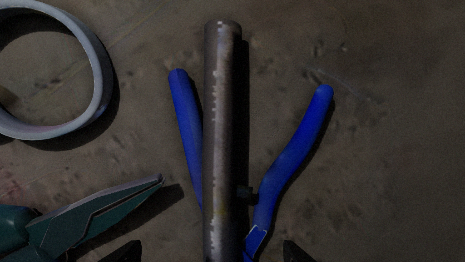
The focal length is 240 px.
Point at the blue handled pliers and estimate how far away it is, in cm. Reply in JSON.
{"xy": [320, 104], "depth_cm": 12.1}
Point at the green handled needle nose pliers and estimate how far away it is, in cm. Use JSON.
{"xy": [96, 213], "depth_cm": 11.6}
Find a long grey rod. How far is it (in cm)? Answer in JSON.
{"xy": [218, 236], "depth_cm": 11.0}
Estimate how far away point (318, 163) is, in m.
0.14
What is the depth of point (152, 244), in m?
0.14
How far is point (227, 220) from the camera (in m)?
0.11
